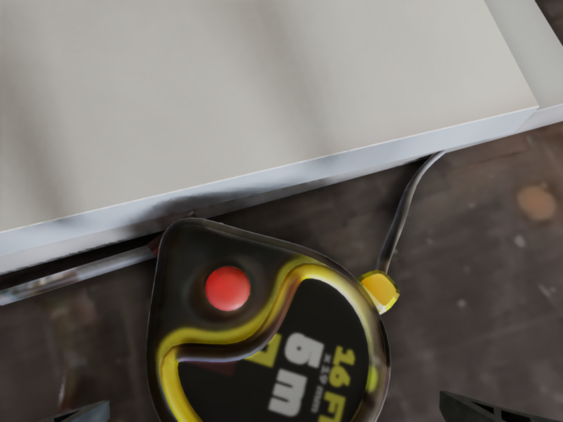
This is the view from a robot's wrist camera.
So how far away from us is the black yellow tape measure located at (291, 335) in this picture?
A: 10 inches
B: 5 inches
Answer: B
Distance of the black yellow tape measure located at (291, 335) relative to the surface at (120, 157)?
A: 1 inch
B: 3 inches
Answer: B
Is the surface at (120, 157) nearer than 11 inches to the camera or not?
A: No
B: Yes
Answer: B
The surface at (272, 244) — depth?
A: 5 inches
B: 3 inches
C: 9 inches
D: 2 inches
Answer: A
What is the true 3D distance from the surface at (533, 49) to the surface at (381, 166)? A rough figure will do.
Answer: 3 inches
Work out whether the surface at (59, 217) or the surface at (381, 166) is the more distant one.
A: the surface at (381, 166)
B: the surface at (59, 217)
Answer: A
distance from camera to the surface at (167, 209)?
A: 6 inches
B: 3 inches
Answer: A
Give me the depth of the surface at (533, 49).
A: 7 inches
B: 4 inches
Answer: A
